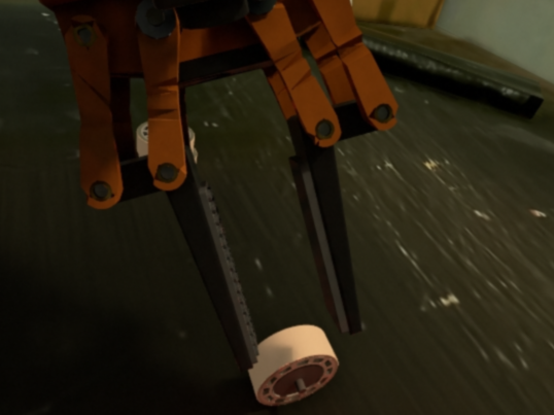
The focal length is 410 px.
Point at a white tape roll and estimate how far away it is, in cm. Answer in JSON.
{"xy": [302, 351], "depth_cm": 17.6}
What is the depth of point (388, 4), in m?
0.98
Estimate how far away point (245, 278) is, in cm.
25.4
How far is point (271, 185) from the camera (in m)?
0.34
